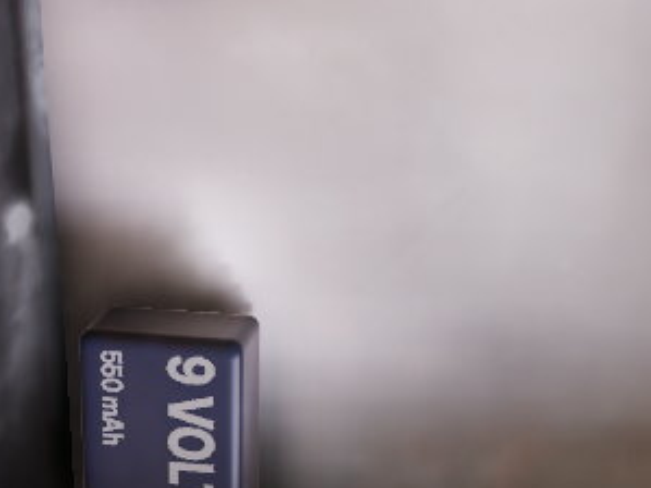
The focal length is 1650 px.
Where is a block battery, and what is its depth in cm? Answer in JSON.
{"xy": [201, 436], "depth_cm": 25.4}
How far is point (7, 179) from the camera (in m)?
0.256
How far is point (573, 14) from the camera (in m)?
0.238
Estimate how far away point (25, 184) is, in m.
0.261
